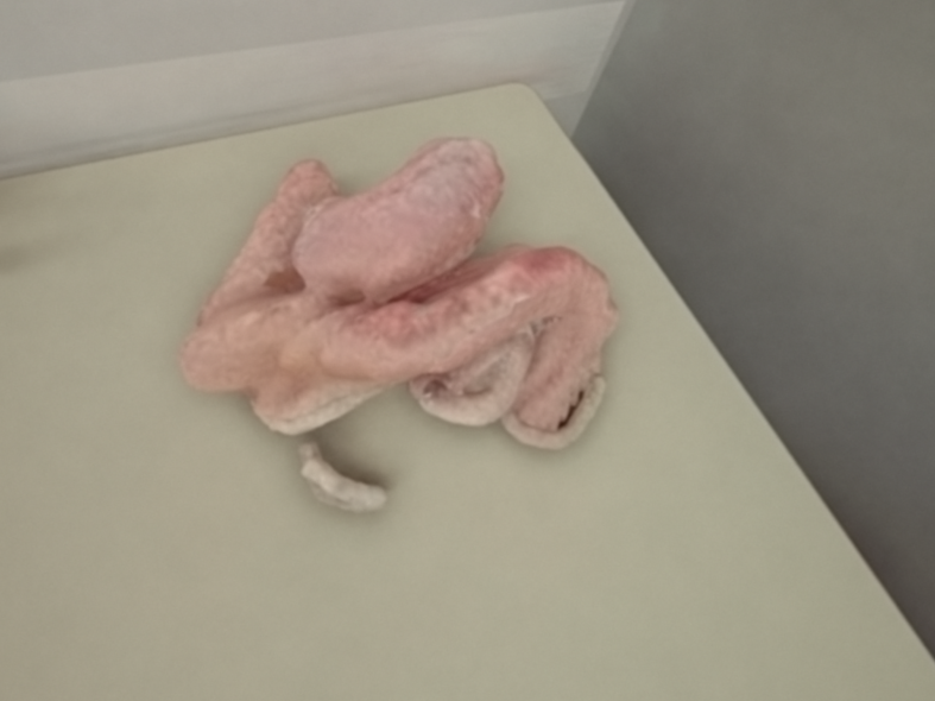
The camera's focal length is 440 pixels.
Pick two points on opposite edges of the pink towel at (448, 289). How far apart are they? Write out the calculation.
Real size ≈ 14.4 cm
Endpoints: (223, 277), (611, 298)
Apparent size = sqrt((611 - 223)^2 + (298 - 277)^2) = 389 px
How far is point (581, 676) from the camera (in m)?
0.153
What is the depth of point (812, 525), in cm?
19.2
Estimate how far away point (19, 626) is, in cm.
13.1
